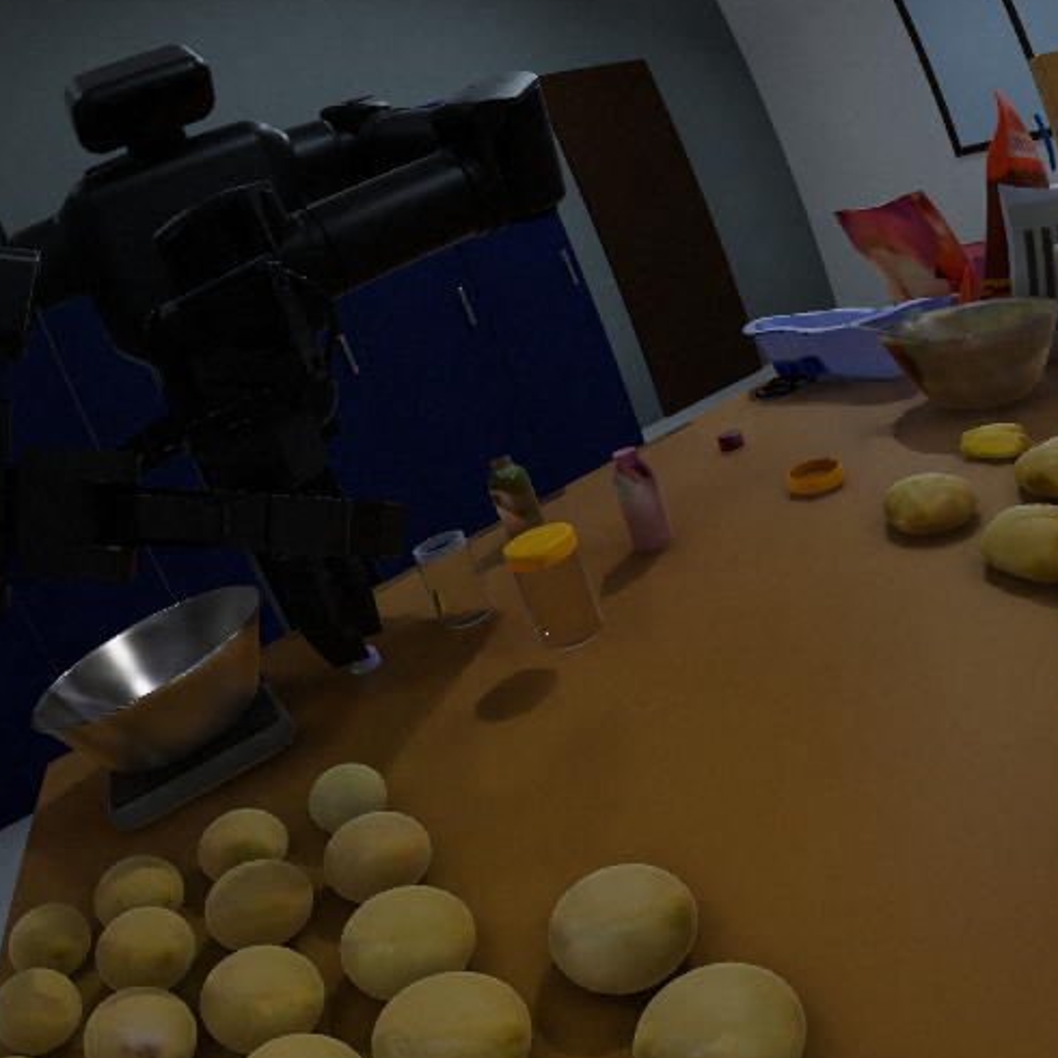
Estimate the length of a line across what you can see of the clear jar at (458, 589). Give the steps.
True size ≈ 7.3 cm
Opposite edges: (434, 535), (473, 623)
Size in the image = √((473 - 434)² + (623 - 535)²) = 96 px
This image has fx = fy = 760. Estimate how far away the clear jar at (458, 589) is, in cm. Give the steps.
Distance from the camera = focal length × true size / size in the image = 760 × 7.3 / 96 = 57.8 cm
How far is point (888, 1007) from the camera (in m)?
0.163
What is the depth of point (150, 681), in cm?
58.5
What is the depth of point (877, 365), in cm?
67.1
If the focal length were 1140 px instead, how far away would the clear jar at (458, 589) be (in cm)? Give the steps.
Distance from the camera = focal length × true size / size in the image = 1140 × 7.3 / 96 = 86.7 cm
